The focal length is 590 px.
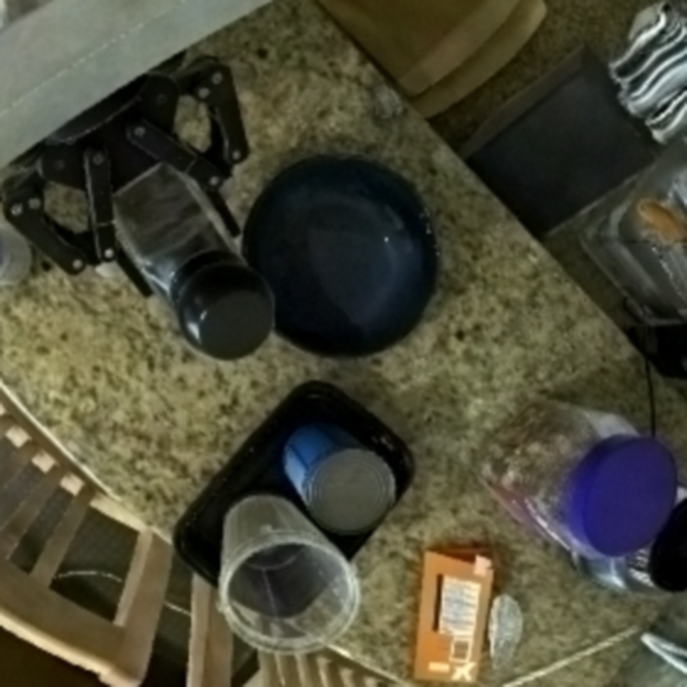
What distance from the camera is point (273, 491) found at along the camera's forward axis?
56.2 centimetres

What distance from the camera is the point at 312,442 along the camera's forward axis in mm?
511

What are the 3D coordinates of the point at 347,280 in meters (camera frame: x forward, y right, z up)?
(0.569, 0.004, 0.060)

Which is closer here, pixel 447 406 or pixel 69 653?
pixel 69 653

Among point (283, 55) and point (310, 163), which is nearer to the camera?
point (310, 163)

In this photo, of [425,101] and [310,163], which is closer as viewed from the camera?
[310,163]

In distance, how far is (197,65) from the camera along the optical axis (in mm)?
281

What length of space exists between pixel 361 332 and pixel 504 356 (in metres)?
0.169

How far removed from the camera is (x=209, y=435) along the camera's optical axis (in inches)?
21.74

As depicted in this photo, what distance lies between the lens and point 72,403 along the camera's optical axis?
0.519 m

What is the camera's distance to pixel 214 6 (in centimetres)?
17.2

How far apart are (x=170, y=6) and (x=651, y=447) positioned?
1.628 feet

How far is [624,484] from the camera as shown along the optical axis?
47.0cm

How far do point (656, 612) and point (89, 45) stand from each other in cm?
88.9

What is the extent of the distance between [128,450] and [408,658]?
37.1 cm

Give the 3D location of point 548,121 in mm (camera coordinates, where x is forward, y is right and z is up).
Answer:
(566, 216, 231)

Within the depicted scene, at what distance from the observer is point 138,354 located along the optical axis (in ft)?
1.742
